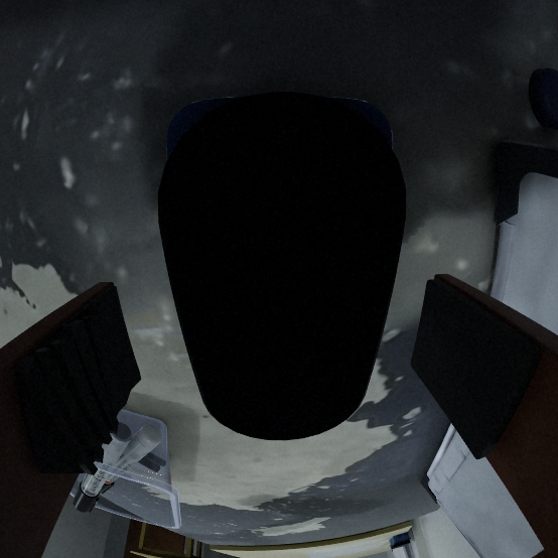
Input: Report the depth value at the board eraser at 294,279. Answer in millimetres. Tell me briefly.
Output: The board eraser at 294,279 sits 67 mm from the camera.
Input: Checking: how far is the board eraser at 294,279 from the dark blue magnet at 554,96 (millimetres)? Use a full sentence.
Output: The board eraser at 294,279 and the dark blue magnet at 554,96 sit about 152 mm from each other.
Input: Along the viewing direction, how far away is the surface at 106,26 (millimetres)? Use a full sentence.
Output: Relative to the camera, the surface at 106,26 sits at a depth of 66 mm.
Input: Find the depth of the dark blue magnet at 554,96. Answer in millimetres. Use a full sentence.
Output: The dark blue magnet at 554,96 has a depth from the camera of 68 mm.
